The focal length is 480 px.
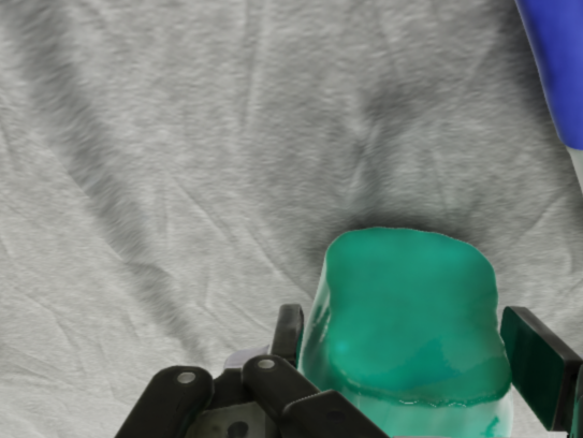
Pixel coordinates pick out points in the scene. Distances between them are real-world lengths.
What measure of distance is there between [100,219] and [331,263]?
77 millimetres

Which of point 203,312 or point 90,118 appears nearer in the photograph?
point 90,118

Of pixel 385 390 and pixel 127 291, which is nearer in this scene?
pixel 385 390

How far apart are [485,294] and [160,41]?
4.44 inches

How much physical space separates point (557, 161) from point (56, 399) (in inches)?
12.43

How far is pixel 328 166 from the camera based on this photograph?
140 millimetres

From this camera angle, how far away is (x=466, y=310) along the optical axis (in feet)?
0.449

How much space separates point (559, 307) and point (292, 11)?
0.173 metres

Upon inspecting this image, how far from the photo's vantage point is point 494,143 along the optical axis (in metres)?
0.136

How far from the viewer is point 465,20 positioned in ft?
0.360

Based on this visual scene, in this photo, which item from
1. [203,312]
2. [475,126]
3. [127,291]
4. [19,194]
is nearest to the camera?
[475,126]

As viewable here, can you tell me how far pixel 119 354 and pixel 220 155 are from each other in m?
0.157

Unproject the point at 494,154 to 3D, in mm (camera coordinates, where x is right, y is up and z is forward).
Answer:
(59, 19, 139)

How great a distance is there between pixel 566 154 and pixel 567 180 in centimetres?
1.2

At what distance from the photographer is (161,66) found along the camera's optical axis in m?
0.121

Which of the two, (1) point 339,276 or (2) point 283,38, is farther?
(1) point 339,276

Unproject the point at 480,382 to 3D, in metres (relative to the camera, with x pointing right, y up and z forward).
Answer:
(0.048, -0.042, 0.119)

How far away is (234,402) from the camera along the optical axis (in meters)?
0.108

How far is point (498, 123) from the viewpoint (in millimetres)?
131

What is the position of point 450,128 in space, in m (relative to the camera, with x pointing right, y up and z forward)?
(0.044, 0.025, 0.134)

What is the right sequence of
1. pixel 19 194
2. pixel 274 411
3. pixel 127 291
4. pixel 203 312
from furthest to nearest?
1. pixel 203 312
2. pixel 127 291
3. pixel 19 194
4. pixel 274 411

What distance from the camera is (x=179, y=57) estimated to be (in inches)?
4.67

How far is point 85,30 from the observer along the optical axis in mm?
117
